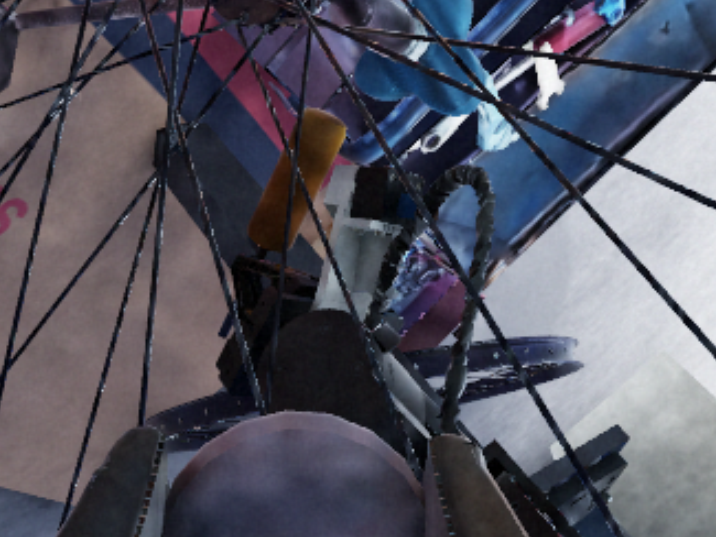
farther from camera: the point at <49, 414> or the point at <302, 489>?
Options: the point at <302, 489> | the point at <49, 414>
Answer:
the point at <49, 414>
At what distance from the camera does the point at <613, 82> appear?
Options: 85.6 cm | 160.4 cm | 300.8 cm
Answer:
85.6 cm
When you look at this picture and think about how far things are from the camera, which would you say is nearer, the point at <38, 337> or the point at <375, 23>?
Options: the point at <375, 23> | the point at <38, 337>
Answer:
the point at <375, 23>
Now find how far the point at <159, 102> is from the point at <613, 82>.
Options: 43.1 cm | 22.9 cm
Answer:
43.1 cm
What's the camera depth reading for the point at <159, 102>?
Options: 137.8 cm | 73.1 cm | 259.9 cm
Answer:
73.1 cm
Guess how far the point at <49, 285> is from the lens.
Options: 146.2 cm | 80.3 cm
Answer:
80.3 cm
